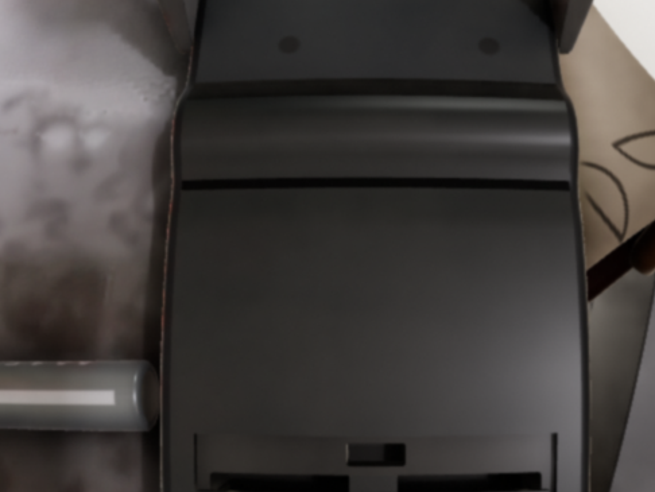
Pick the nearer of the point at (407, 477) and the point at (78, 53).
the point at (407, 477)

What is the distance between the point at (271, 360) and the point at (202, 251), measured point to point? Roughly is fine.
0.02 m

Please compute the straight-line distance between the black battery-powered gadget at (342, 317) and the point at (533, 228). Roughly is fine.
0.04 m

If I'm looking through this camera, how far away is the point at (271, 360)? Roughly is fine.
0.11 m

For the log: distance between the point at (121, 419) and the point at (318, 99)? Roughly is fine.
0.07 m

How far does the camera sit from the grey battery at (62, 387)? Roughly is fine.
0.12 m

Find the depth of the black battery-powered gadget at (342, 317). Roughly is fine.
0.11 m

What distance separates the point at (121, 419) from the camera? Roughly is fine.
0.12 m

